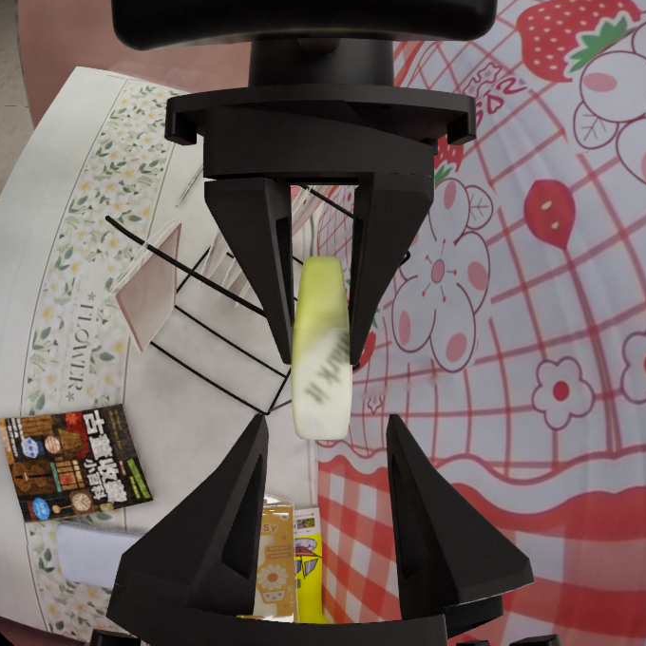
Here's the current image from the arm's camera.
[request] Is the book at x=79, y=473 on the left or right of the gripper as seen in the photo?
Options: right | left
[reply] left
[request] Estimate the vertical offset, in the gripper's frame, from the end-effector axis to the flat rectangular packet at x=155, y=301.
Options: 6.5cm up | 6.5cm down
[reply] 6.5cm down
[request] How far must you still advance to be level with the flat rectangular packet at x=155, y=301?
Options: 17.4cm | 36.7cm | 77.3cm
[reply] 17.4cm
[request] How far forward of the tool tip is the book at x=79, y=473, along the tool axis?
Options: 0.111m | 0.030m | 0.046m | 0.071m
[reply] 0.046m
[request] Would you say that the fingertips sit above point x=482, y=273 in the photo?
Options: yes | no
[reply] no
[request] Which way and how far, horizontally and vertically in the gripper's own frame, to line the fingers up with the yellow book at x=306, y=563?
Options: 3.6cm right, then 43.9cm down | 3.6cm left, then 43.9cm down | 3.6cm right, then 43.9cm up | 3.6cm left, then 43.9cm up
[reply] 3.6cm left, then 43.9cm down
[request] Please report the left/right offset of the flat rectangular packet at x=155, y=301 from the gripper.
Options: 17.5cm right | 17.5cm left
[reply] 17.5cm left
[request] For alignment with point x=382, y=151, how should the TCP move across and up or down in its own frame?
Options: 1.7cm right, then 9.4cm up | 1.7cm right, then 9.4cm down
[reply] 1.7cm right, then 9.4cm up
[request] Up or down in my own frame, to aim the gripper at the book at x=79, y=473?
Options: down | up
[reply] down
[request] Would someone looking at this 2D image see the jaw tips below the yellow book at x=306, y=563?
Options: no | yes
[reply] no
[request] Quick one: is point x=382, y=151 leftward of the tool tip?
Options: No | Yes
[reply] No
